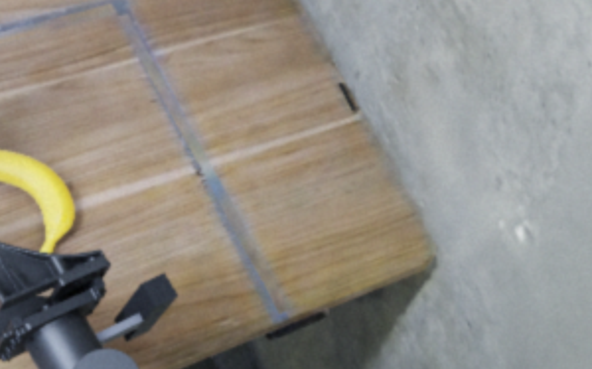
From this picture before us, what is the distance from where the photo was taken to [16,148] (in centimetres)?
139.0

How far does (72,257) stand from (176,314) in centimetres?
29.8

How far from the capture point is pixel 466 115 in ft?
4.176

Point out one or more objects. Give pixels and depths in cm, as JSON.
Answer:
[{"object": "yellow banana", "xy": [56, 208], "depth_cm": 132.6}]

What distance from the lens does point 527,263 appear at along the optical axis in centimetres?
124.7

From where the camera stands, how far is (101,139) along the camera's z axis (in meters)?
1.416

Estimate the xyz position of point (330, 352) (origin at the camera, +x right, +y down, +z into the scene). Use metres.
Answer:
(0.056, 0.265, 1.849)

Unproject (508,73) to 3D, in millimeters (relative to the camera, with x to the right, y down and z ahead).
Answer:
(218, -114, 1176)

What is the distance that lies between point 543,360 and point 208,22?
619mm

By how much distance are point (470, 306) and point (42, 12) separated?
0.650 meters

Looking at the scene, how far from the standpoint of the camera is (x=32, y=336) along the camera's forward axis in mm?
1044

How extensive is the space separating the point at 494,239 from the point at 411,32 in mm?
257

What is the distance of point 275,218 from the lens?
1.405 meters

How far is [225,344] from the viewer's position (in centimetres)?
131.8

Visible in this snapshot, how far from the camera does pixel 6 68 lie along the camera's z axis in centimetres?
144.2
